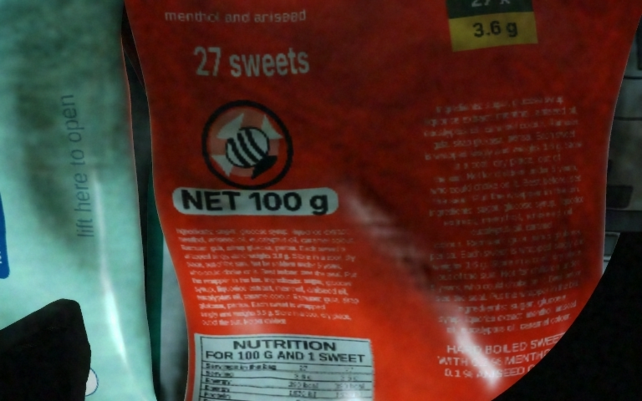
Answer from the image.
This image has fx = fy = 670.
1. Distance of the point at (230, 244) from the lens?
6 inches
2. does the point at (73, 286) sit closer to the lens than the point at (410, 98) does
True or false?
false
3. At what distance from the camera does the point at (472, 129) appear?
5 inches
